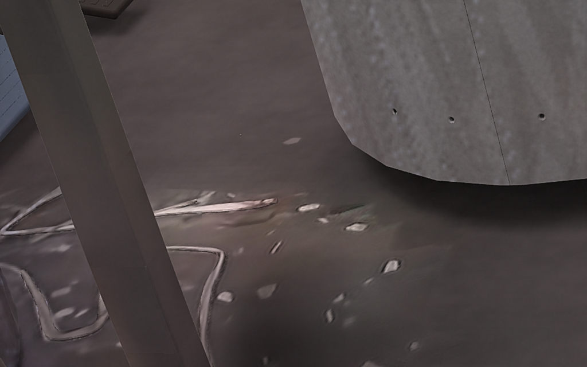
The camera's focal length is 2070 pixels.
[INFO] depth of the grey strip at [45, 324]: 1.92 m
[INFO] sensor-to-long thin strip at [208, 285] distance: 1.90 m
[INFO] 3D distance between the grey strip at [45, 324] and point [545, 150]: 0.49 m
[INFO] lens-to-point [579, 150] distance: 1.77 m
